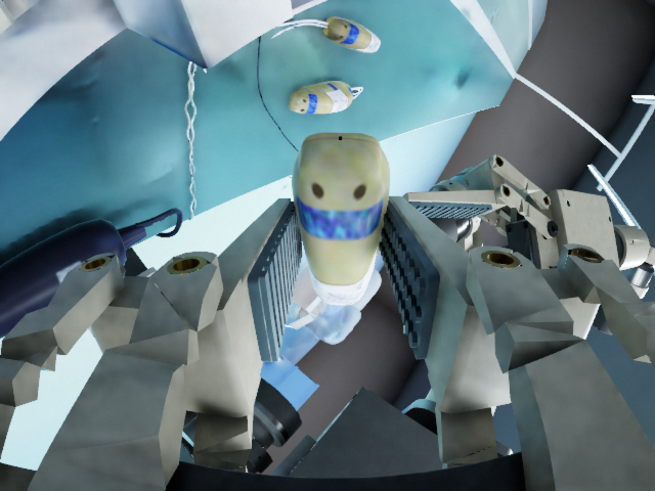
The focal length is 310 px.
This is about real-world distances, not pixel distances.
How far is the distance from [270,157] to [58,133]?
0.748ft

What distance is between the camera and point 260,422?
0.333 metres

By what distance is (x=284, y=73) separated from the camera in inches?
10.07

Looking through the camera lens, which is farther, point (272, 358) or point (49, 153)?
point (49, 153)

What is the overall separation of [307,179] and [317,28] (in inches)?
9.89

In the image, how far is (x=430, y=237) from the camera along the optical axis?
0.205 feet

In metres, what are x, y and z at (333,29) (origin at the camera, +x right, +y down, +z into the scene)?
(0.005, -0.203, 0.243)

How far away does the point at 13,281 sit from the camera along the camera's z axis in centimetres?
11.7

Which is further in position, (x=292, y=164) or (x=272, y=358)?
(x=292, y=164)

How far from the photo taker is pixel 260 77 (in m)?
0.237

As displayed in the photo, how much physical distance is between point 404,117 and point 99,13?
0.609 m

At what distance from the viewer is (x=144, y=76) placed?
15.4 cm

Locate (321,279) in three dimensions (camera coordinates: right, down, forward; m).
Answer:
(-0.002, 0.010, 0.094)

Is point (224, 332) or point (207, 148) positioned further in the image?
point (207, 148)

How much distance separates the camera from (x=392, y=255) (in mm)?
78

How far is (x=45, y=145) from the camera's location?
12.3 cm

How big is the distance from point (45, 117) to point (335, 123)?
340mm
